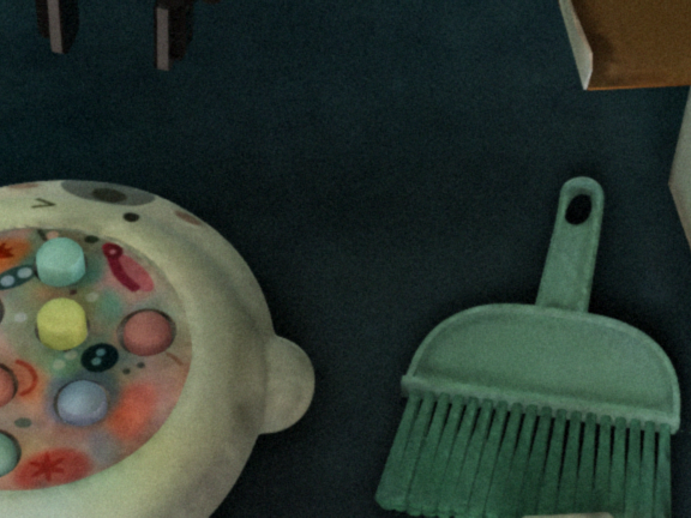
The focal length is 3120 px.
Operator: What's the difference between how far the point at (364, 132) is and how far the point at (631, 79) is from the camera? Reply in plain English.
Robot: Approximately 0.6 feet.
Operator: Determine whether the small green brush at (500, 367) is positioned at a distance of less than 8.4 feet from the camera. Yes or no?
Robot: yes
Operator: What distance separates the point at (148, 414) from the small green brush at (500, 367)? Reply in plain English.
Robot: About 0.5 feet, straight-line.
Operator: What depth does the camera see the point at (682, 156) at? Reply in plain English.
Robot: 4.7 feet, roughly.
